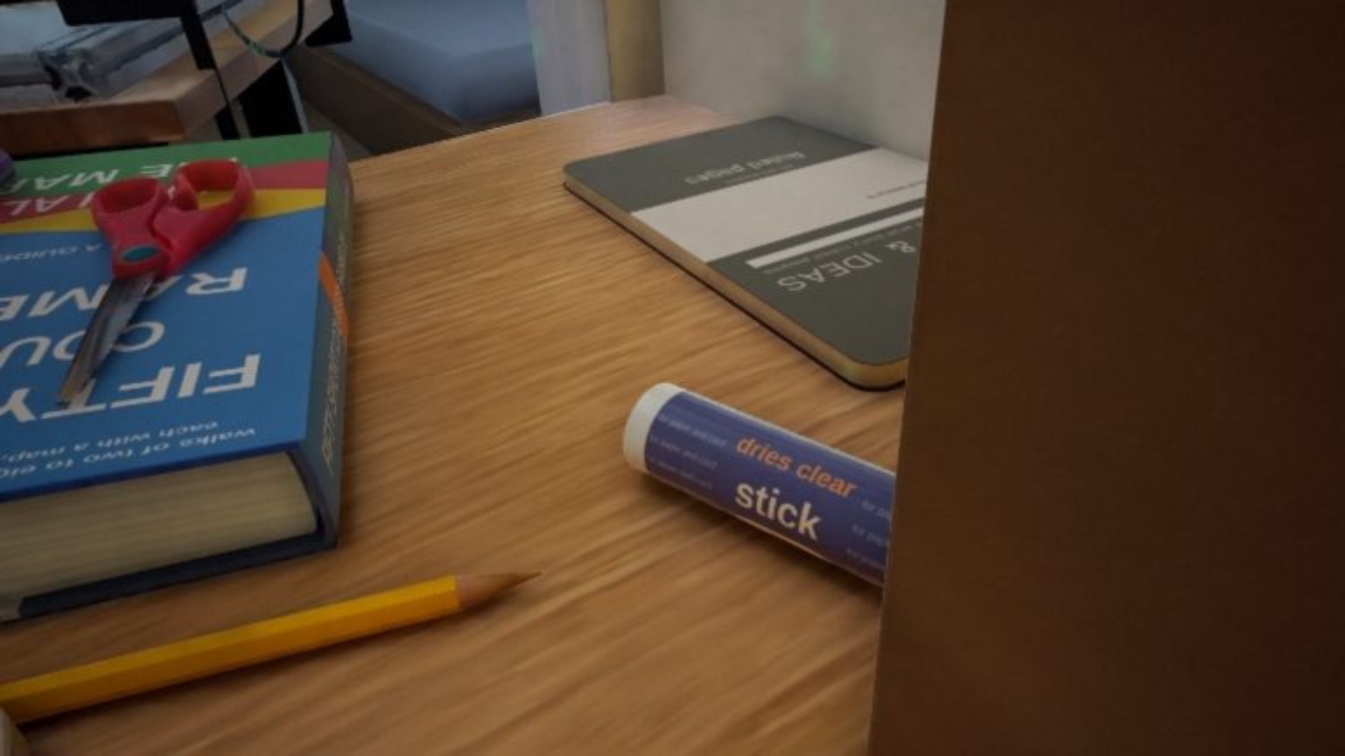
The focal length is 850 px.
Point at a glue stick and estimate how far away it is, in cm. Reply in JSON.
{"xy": [802, 478], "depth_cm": 17.2}
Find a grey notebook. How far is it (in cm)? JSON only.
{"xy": [811, 198], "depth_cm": 32.9}
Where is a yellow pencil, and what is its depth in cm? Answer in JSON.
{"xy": [310, 634], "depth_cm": 16.3}
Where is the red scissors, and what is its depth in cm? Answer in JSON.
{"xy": [142, 242], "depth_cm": 24.3}
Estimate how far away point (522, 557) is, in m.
0.19
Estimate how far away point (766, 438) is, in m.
0.18
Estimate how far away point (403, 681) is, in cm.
16.0
